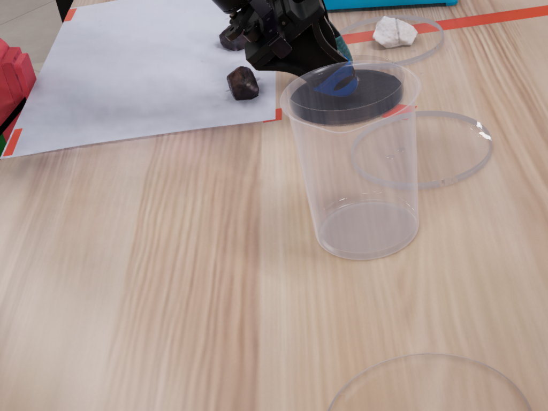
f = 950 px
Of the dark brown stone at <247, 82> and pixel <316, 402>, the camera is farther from the dark brown stone at <247, 82>.
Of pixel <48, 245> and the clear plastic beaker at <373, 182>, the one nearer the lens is the clear plastic beaker at <373, 182>.
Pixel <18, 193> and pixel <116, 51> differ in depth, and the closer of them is pixel <18, 193>.
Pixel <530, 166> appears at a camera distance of 59.8 cm.
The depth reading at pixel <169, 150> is 68.8 cm.
